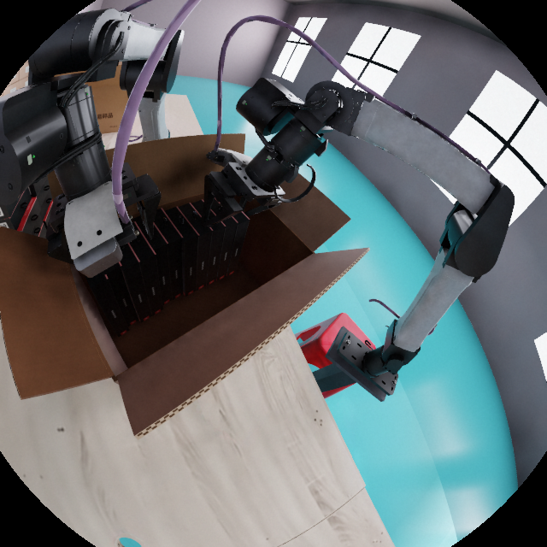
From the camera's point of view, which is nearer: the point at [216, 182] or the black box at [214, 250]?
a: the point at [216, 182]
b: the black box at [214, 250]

a: the point at [216, 182]

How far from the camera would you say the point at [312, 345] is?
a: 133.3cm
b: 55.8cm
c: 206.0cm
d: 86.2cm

d: 86.2cm

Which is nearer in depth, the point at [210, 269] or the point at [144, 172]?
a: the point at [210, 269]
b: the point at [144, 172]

b: the point at [144, 172]

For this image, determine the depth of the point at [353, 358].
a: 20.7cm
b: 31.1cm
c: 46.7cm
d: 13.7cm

c: 46.7cm

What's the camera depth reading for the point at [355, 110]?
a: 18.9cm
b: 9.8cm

a: 18.9cm

